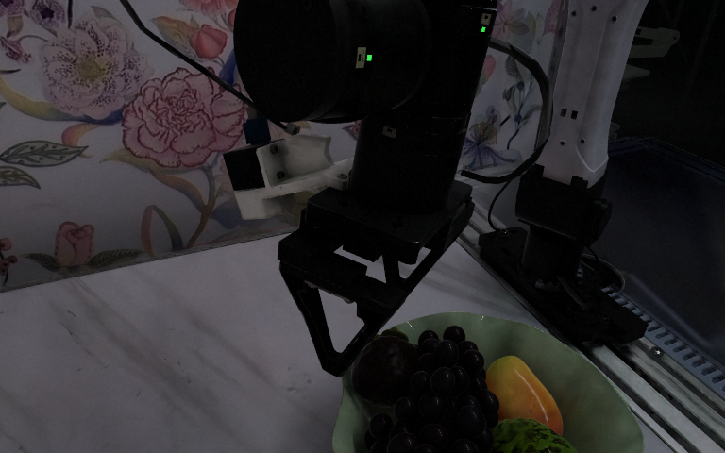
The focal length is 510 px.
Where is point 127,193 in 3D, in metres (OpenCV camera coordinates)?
(-0.312, -0.043, 0.683)

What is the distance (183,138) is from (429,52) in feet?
1.754

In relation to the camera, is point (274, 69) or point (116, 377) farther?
point (116, 377)

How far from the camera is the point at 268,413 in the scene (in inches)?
18.02

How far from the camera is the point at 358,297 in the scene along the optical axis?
24.6cm

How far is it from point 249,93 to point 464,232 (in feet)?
1.807

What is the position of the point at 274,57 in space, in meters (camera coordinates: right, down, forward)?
(-0.033, -0.063, 0.192)

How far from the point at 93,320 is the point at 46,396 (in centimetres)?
10.3

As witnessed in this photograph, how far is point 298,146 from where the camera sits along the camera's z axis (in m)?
0.312

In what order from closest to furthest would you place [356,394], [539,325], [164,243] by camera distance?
[356,394] < [539,325] < [164,243]

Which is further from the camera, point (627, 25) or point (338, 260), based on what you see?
point (627, 25)

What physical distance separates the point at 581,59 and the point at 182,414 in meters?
0.466

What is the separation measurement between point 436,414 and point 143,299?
1.269 ft

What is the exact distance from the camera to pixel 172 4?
0.597m

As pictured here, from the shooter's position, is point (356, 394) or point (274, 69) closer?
point (274, 69)

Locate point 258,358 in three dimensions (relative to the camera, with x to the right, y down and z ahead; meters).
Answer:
(-0.104, 0.132, 0.514)

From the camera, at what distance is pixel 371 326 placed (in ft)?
0.897

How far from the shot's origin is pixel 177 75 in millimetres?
636

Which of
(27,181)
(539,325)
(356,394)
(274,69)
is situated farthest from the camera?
(27,181)

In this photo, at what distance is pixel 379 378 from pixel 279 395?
13.6 cm

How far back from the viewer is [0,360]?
50.7 centimetres

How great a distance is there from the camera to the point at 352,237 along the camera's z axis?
0.846ft

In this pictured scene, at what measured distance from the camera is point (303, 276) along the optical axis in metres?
0.257
